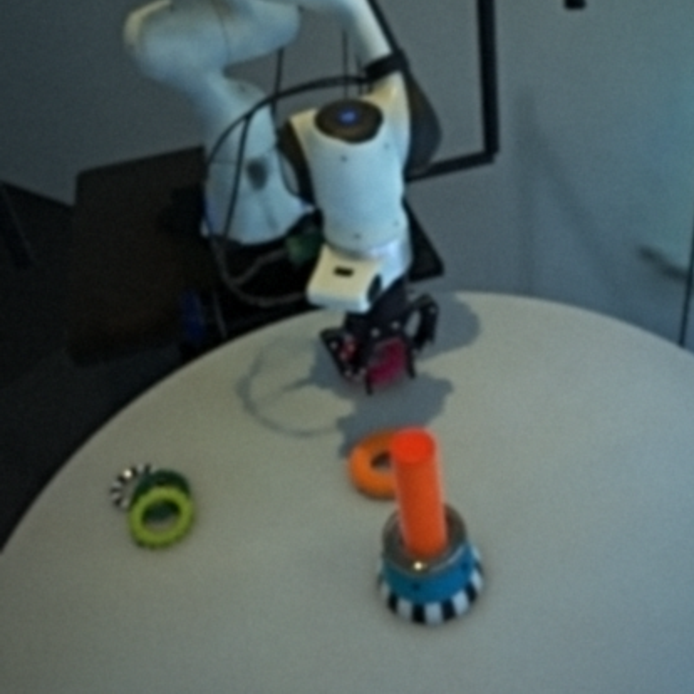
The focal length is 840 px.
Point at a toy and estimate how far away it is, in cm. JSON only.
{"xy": [421, 513], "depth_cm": 76.1}
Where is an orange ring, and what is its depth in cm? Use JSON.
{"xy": [381, 485], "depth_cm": 92.2}
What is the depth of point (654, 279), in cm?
207.8
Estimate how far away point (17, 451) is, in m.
2.377
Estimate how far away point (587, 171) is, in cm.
201.9
